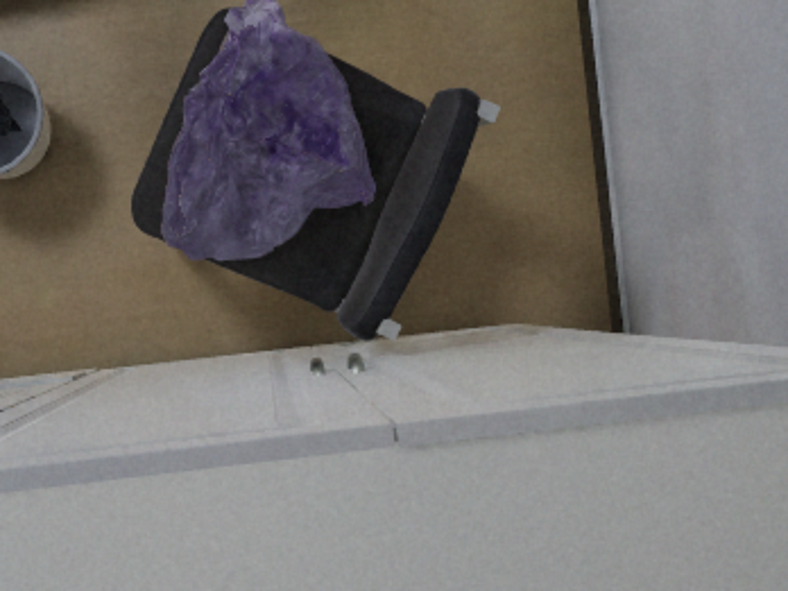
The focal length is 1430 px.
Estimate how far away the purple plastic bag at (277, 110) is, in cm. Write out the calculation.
Actual size ≈ 31.4 cm
Edges: (167, 164), (344, 78)
Apparent size = √((344 - 167)² + (164 - 78)²) = 197 px
Depth = focal length · actual size / apparent size = 1430 · 31.4 / 197 = 227.9 cm
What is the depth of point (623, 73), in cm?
255.0
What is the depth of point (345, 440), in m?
0.997
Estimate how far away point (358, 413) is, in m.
1.106
